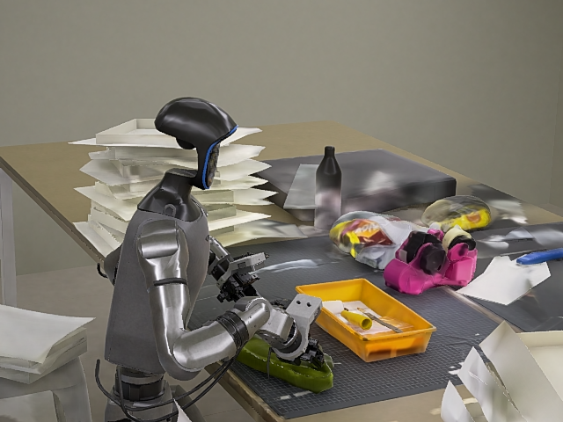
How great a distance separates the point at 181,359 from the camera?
192.7cm

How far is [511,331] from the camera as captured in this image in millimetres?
1810

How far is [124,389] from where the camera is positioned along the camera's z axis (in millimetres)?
2209

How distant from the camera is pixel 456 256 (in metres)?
2.689

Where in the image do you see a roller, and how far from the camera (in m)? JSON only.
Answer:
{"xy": [360, 321], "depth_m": 2.348}

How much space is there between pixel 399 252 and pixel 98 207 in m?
0.777

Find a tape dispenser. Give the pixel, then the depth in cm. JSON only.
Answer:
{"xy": [431, 257], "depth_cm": 263.4}

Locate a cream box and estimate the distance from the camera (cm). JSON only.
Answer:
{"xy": [147, 130], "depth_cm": 304.3}

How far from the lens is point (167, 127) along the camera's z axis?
207.8 cm

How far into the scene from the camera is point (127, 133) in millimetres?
2999

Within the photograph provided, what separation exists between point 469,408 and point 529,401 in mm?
181

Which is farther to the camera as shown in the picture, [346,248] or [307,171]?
[307,171]

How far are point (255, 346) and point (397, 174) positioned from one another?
1222 millimetres

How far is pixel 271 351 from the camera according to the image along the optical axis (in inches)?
84.39

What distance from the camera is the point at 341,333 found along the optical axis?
7.763ft

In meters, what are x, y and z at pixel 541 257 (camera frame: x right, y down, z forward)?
(0.605, 0.107, 2.868)

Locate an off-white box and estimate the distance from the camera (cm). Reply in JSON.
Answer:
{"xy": [38, 373], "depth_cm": 266.7}

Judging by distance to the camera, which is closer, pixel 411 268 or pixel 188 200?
pixel 188 200

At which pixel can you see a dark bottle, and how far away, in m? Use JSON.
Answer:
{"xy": [326, 202], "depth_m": 3.092}

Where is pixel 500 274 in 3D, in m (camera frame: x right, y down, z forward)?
(0.495, 0.145, 2.793)

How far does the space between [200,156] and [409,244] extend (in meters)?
0.731

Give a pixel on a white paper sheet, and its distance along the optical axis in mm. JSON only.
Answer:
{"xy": [494, 281], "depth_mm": 2745}

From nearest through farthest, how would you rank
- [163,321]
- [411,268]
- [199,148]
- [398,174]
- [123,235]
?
[163,321] < [199,148] < [411,268] < [123,235] < [398,174]
